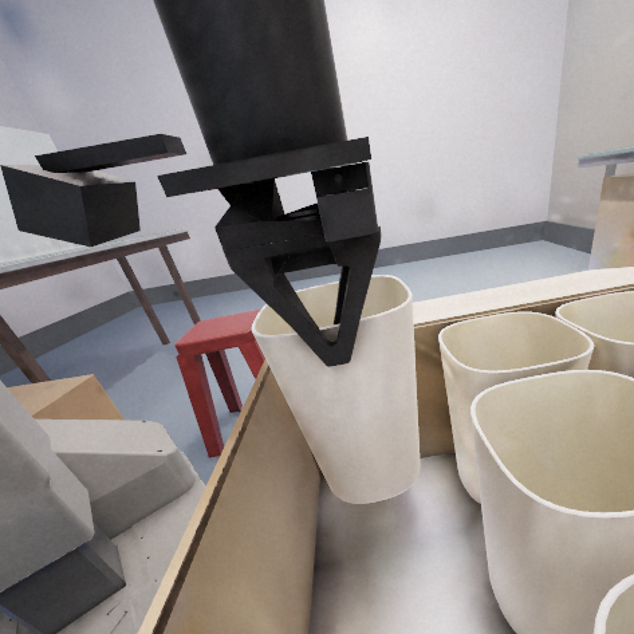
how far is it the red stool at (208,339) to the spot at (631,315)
approx. 45.1in
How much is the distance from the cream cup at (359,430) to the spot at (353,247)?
approx. 5.0in
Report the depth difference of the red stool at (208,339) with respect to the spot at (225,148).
approx. 42.1in
